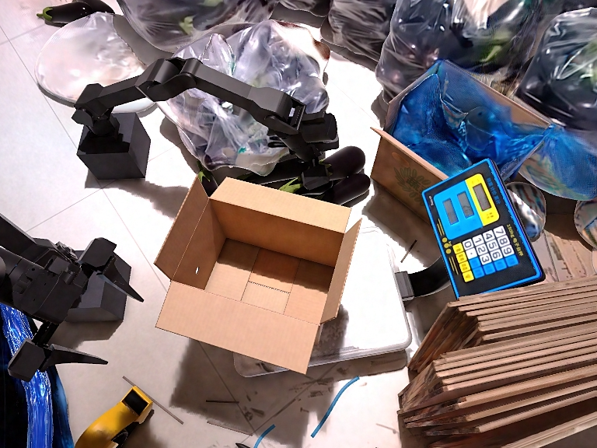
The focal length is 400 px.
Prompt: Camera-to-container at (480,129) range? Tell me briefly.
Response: 954 millimeters from the camera.

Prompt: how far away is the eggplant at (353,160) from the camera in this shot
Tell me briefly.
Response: Roughly 1099 millimeters.

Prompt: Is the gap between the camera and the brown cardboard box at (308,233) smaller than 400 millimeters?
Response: Nope

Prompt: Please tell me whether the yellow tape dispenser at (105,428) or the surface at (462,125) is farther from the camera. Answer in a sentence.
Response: The surface at (462,125) is more distant.

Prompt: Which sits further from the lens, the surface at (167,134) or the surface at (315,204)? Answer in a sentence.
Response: The surface at (167,134) lies farther out.

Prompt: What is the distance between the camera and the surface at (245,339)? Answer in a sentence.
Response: I'd say 704 millimeters.

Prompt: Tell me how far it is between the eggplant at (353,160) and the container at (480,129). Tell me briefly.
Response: Around 322 millimeters.

